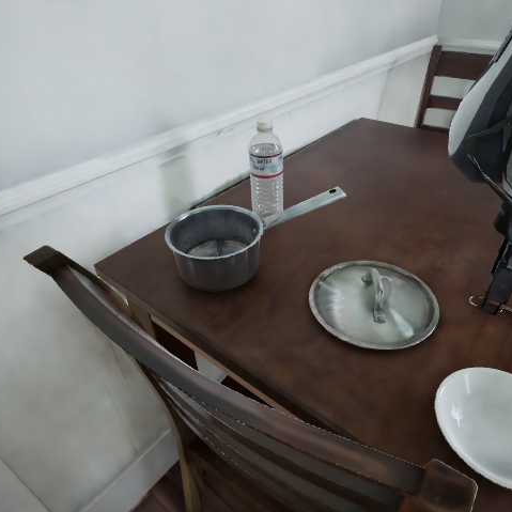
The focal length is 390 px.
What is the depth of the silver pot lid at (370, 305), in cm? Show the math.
Physical size: about 18.9 cm
Edges: (309, 305), (437, 305)
Apparent size = 437 - 309 = 128 px
Distance = focal length * physical size / apparent size = 390 * 18.9 / 128 = 57.6 cm
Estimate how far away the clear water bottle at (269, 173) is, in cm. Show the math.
Physical size: about 6.2 cm
Edges: (250, 175), (283, 173)
Apparent size = sqrt((283 - 250)^2 + (175 - 173)^2) = 33 px
Distance = focal length * physical size / apparent size = 390 * 6.2 / 33 = 73.3 cm
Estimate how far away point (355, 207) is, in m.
0.83
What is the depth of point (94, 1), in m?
0.56
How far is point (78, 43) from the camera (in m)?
0.56
